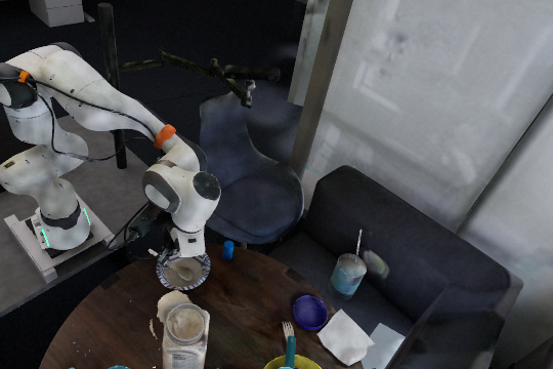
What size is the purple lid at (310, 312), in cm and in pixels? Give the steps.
Physical size ≈ 9.7 cm
Opposite edges: (292, 312), (327, 312)
Size in pixels = 327 - 292 = 35 px
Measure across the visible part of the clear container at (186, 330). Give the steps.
Physical size ≈ 9.7 cm
Opposite edges: (163, 336), (207, 341)
Size in pixels = √((207 - 163)² + (341 - 336)²) = 44 px
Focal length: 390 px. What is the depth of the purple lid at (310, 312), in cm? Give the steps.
Depth = focal length × physical size / size in pixels = 390 × 9.7 / 35 = 108.1 cm
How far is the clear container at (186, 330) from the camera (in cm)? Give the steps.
Depth = focal length × physical size / size in pixels = 390 × 9.7 / 44 = 86.0 cm
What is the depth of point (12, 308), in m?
1.234
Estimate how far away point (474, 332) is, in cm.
146.2
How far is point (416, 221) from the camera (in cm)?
184.5
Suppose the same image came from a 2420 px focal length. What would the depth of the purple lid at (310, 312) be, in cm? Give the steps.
Depth = focal length × physical size / size in pixels = 2420 × 9.7 / 35 = 670.7 cm
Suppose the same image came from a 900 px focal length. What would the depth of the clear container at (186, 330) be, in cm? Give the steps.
Depth = focal length × physical size / size in pixels = 900 × 9.7 / 44 = 198.4 cm
